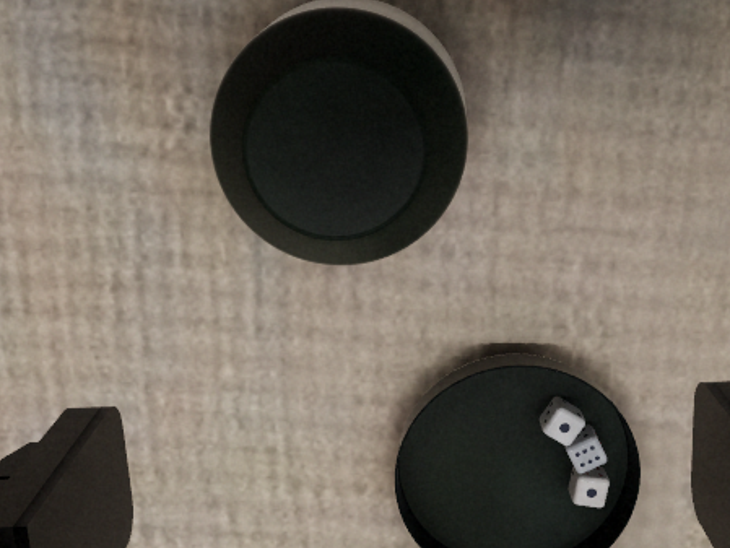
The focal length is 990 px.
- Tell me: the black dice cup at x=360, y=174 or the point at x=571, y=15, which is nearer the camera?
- the black dice cup at x=360, y=174
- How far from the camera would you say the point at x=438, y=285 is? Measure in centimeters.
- 33.1 centimeters
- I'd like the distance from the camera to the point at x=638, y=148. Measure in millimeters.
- 316 millimeters
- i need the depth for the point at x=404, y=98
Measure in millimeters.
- 249 millimeters
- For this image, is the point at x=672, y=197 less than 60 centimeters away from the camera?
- yes
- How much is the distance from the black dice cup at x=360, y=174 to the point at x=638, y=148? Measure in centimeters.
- 11.0 centimeters
